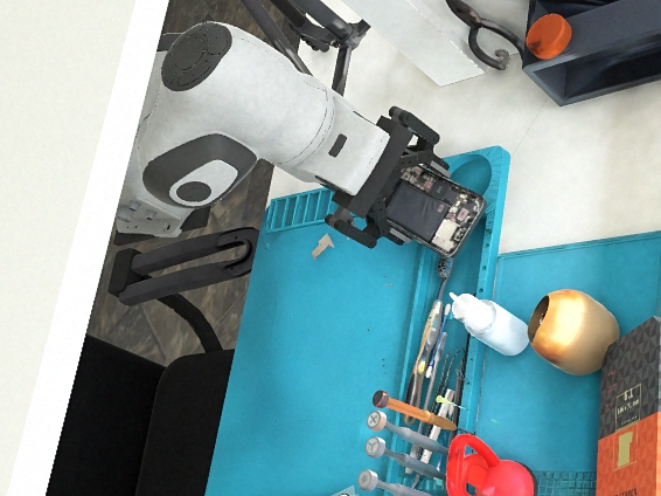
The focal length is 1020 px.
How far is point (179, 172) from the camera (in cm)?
91.6
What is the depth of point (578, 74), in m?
1.039
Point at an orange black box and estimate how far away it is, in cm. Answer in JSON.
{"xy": [619, 484], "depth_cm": 82.7}
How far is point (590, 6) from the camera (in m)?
1.014
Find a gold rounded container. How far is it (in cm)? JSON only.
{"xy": [577, 344], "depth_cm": 88.3}
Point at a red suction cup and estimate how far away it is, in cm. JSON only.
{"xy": [492, 476], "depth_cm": 92.8}
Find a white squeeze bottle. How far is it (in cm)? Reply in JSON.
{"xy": [512, 343], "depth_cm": 96.5}
